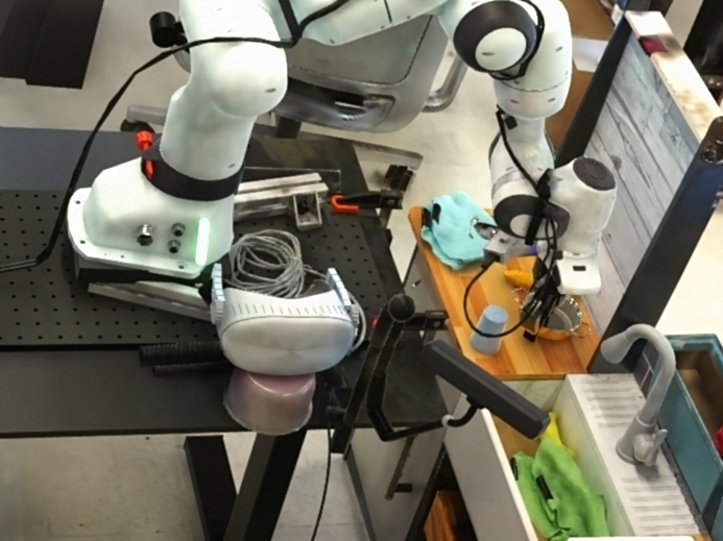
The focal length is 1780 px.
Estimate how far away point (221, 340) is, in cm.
225.0
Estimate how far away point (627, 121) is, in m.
2.833
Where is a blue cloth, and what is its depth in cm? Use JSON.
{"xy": [451, 214], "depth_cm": 298.9}
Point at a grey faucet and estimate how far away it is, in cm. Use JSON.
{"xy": [620, 344], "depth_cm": 262.7}
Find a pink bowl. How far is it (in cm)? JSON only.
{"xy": [258, 409], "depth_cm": 226.9}
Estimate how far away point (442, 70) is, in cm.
442.7
